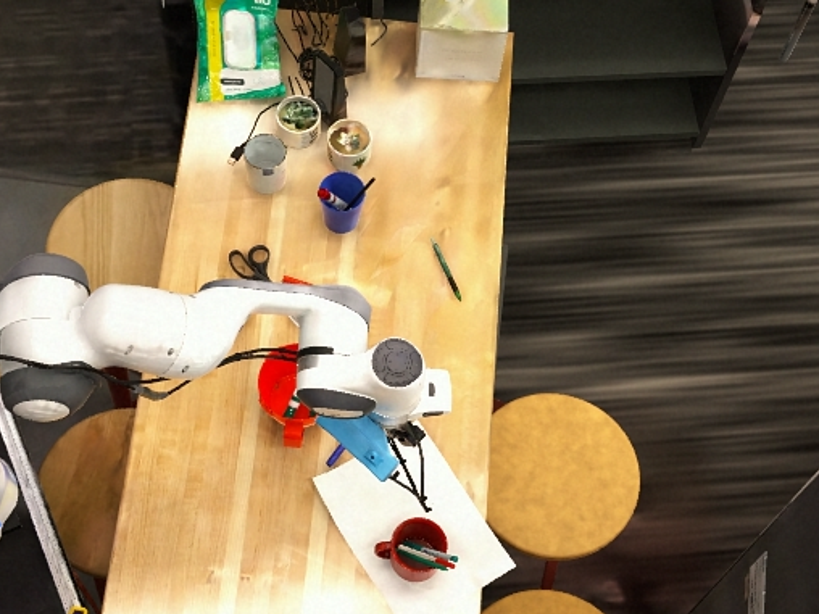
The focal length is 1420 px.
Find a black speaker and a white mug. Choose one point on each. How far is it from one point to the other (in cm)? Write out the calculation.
Black speaker: at (324, 71), depth ≈ 249.5 cm
White mug: at (261, 176), depth ≈ 248.4 cm
Gap across the image ≈ 21.5 cm
Depth gap = 249.5 - 248.4 = 1.1 cm
Total distance = sqrt(gap across the image^2 + depth gap^2) = sqrt(21.5^2 + 1.1^2) = 21.5 cm
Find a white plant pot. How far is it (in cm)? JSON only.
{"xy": [342, 139], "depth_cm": 255.7}
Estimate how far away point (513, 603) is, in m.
2.604
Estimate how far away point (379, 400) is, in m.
1.947
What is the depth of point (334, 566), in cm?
227.6
